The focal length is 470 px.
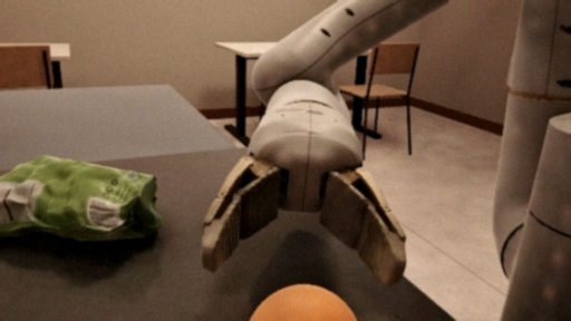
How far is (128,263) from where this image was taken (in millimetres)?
406

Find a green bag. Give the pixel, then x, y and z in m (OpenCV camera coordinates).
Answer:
(25, 197), at (-0.233, 0.033, 0.419)

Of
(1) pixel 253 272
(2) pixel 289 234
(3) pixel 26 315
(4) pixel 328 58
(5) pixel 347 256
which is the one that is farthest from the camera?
(4) pixel 328 58

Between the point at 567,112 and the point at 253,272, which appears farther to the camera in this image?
the point at 567,112

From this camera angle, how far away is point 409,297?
373mm

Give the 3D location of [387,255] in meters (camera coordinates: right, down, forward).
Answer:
(0.065, 0.060, 0.297)

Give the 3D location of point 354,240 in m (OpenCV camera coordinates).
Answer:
(0.049, 0.057, 0.337)

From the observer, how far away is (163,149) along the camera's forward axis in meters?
0.733

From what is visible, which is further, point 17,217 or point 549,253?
point 549,253

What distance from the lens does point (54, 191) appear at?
42.1cm

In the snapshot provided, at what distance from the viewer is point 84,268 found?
1.302ft

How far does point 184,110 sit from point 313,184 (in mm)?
676

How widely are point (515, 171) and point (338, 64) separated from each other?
1.043 ft

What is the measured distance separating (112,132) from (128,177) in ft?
1.367

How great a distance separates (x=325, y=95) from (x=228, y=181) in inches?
6.08

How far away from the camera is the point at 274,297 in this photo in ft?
0.879

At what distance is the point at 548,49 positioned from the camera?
0.586 m

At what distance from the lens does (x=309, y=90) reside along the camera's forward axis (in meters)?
0.441
